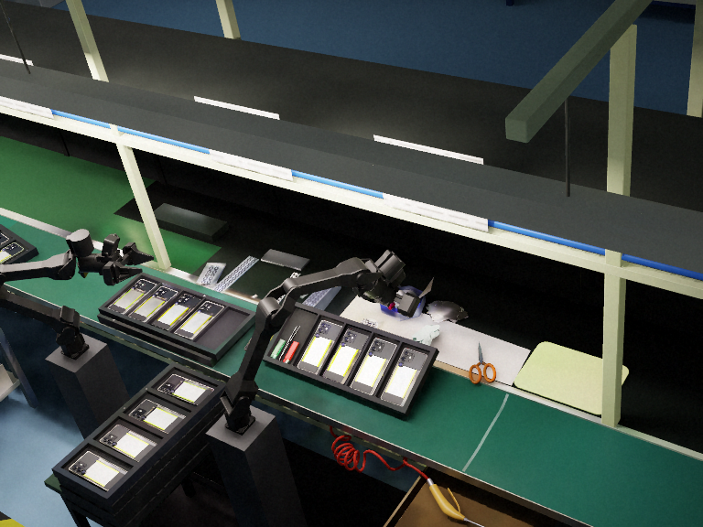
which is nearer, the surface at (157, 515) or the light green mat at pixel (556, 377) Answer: the light green mat at pixel (556, 377)
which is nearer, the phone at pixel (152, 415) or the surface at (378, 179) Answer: the surface at (378, 179)
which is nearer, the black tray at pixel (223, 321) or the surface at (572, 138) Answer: the surface at (572, 138)
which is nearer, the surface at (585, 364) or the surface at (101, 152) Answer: the surface at (585, 364)
